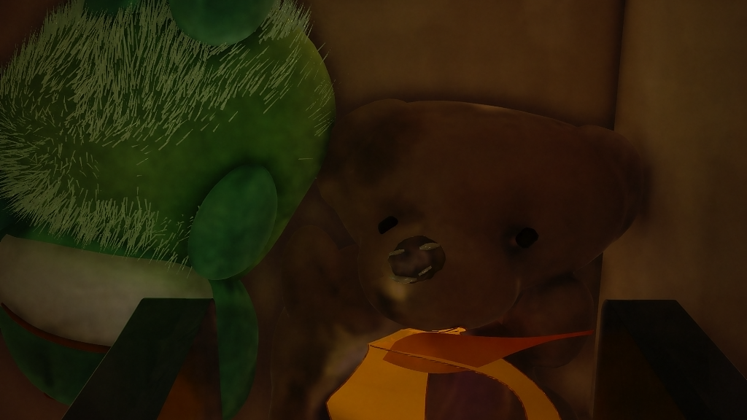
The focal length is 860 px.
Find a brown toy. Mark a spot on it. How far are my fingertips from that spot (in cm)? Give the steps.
Where the fingertips would meet: pixel (409, 373), depth ≈ 9.5 cm
Brown toy: pixel (395, 307), depth ≈ 11.0 cm
Ahead = object depth − fingertip depth = 11.0 − 9.5 = 1.5 cm
Right of the fingertips ≈ -0.1 cm
Down from the fingertips ≈ -0.6 cm
Distance = √(ahead² + right² + down²) = √(1.5² + (-0.1)² + (-0.6)²) = 1.6 cm
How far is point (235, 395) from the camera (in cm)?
12.0
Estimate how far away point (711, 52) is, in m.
0.102
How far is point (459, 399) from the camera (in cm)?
11.8
